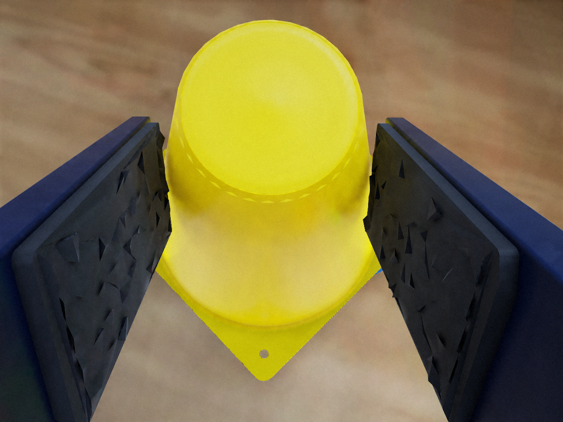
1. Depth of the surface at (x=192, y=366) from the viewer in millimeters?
Roughly 282 mm from the viewpoint.
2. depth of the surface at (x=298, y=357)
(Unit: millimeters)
I'd say 284 mm.
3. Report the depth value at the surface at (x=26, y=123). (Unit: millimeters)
Somewhere near 294 mm.
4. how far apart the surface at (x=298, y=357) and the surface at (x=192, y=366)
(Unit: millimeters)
72 mm or so.
